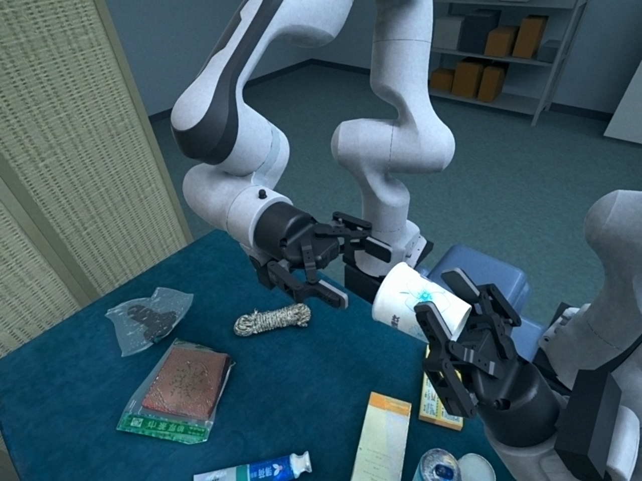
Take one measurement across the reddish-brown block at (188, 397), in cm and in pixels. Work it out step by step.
True size ~ 16.4 cm
Edge pixels: (143, 381), (216, 408)
Apparent size = sqrt((216 - 143)**2 + (408 - 381)**2) = 78 px
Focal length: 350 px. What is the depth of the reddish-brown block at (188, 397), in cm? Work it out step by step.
Depth = focal length * true size / apparent size = 350 * 16.4 / 78 = 73.6 cm
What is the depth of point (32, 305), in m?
1.13
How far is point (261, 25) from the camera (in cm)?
43.8
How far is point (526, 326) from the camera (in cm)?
122.2
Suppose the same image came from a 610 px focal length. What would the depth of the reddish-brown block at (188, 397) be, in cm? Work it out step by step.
Depth = focal length * true size / apparent size = 610 * 16.4 / 78 = 128.3 cm
